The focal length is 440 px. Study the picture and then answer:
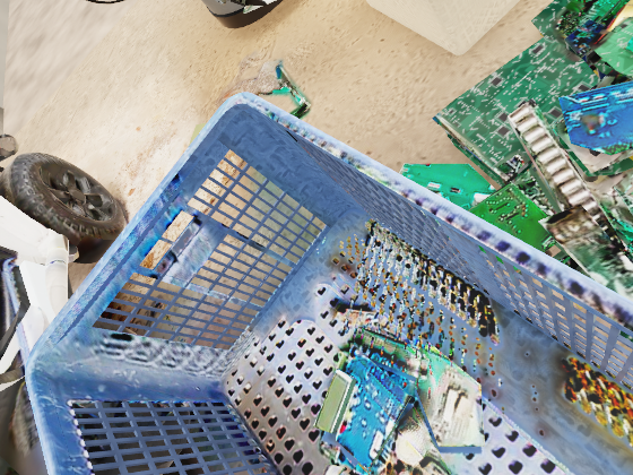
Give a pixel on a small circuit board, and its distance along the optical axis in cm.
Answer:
[414, 465], 53.4 cm

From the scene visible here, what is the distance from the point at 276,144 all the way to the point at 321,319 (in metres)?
0.28

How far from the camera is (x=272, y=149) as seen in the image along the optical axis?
1.864 ft

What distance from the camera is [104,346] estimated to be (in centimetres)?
56.5

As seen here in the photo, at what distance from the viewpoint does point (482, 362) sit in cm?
54.9

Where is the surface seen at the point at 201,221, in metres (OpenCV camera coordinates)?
(-0.147, -0.022, 0.559)

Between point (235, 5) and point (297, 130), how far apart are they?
0.79 m

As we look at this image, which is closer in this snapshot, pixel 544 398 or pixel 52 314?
pixel 544 398

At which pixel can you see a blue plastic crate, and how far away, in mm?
(555, 457), 482 mm

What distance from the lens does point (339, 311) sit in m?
0.67

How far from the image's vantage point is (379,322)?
635mm

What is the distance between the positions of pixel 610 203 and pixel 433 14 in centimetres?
38.2

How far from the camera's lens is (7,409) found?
0.52 metres

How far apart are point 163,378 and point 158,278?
169 mm

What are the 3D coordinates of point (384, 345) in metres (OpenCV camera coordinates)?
(0.091, 0.143, 0.603)

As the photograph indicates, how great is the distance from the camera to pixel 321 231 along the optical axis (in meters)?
0.72

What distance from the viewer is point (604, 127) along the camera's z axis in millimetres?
453

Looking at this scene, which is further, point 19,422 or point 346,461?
point 346,461

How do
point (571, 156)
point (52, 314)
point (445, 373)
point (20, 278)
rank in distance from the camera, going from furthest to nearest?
point (20, 278) → point (52, 314) → point (445, 373) → point (571, 156)

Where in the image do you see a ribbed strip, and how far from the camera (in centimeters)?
(530, 120), 50.0 centimeters
